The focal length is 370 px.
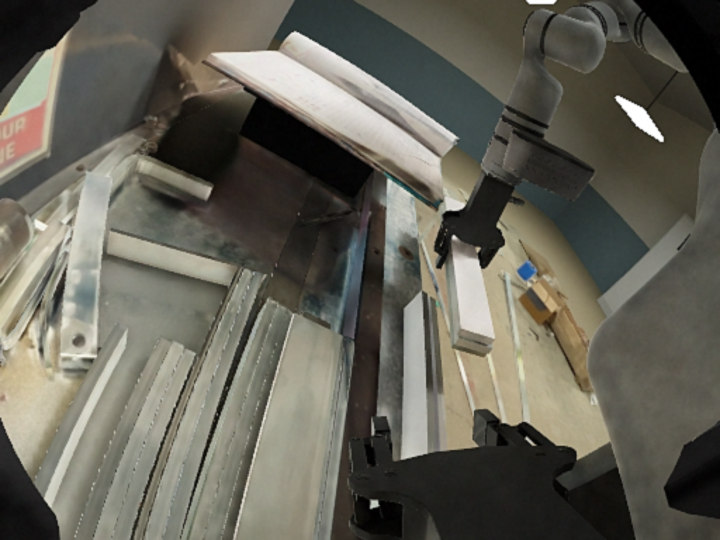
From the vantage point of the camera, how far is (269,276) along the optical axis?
39.7cm

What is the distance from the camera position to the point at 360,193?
2.209 ft

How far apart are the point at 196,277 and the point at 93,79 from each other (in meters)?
0.243

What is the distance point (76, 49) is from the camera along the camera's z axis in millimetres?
230

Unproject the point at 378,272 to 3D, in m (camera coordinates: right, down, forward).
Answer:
(0.024, 0.003, 0.470)

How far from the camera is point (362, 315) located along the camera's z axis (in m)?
0.393

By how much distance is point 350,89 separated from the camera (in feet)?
1.754

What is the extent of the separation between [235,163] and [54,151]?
26.8 cm

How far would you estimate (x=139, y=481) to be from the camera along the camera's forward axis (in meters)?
0.168

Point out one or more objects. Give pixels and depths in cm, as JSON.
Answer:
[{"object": "flat metal strip", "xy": [296, 383], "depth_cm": 26.8}, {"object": "long bar", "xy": [148, 499], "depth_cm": 16.4}, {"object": "open paper notebook", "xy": [374, 132], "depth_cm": 45.7}]

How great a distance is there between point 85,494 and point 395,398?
0.300 m

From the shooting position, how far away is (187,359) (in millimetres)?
246

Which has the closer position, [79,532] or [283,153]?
[79,532]

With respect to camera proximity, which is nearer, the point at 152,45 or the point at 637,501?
the point at 637,501

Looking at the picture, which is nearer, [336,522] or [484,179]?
[336,522]

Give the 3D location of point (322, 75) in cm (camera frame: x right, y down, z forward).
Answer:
(-5.8, -30.6, 53.1)

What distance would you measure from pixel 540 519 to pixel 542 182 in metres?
0.322

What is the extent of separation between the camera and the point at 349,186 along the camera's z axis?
0.624 metres
